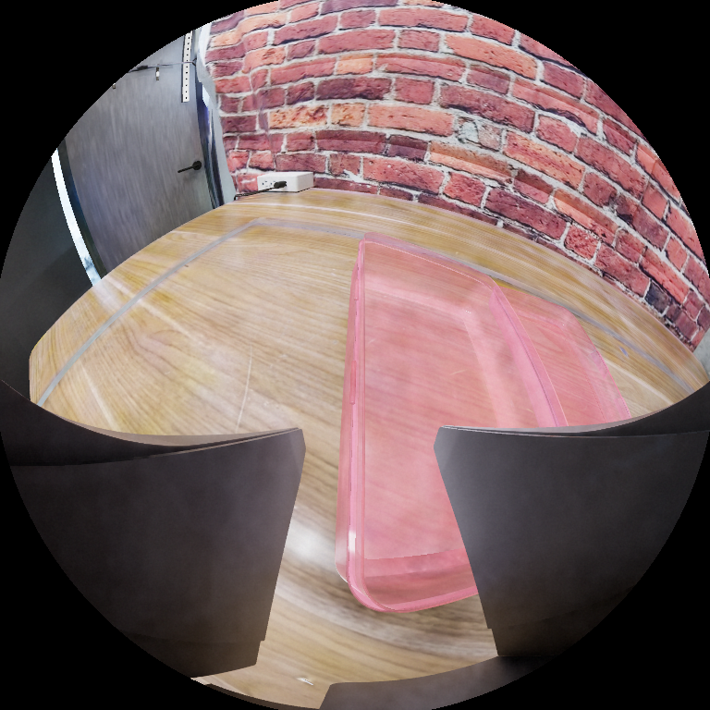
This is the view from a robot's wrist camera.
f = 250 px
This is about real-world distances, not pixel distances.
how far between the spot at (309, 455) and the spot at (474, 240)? 39 cm.
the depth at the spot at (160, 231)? 115 cm.
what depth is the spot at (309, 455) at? 13 cm.
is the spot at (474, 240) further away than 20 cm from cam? Yes.
